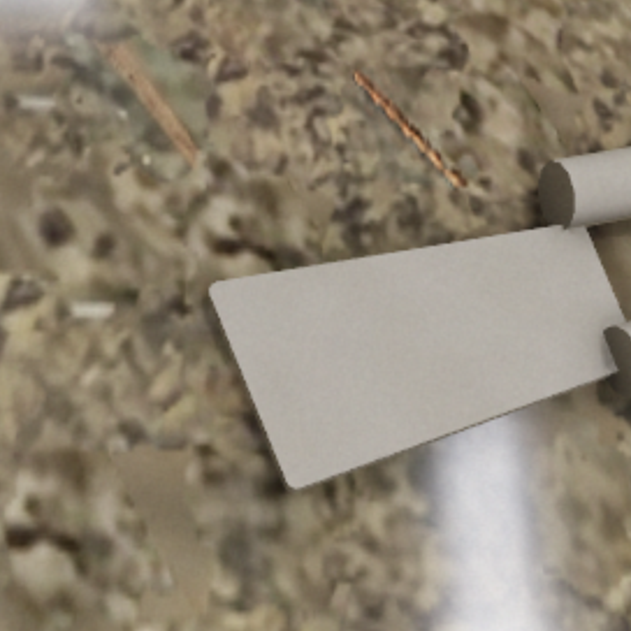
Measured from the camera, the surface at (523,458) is 160 millimetres away.
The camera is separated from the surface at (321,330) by 157 millimetres.
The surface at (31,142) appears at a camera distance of 171 millimetres.
